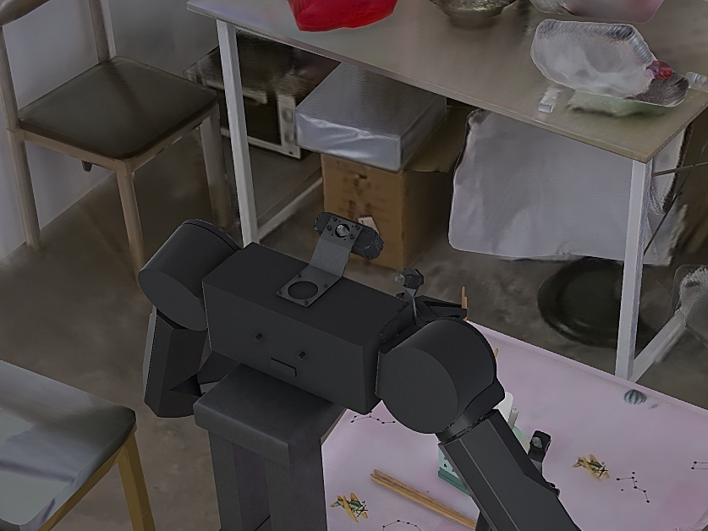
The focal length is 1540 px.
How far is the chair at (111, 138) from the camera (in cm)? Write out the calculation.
Physical size ≈ 53.1 cm
Endpoints: (10, 152), (219, 125)
Size in pixels = √((219 - 10)² + (152 - 125)²) = 211 px
Distance from the camera = focal length × physical size / size in pixels = 1540 × 53.1 / 211 = 387.6 cm
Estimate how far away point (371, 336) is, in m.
1.936
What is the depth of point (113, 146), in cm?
374.7
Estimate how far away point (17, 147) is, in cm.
389.1
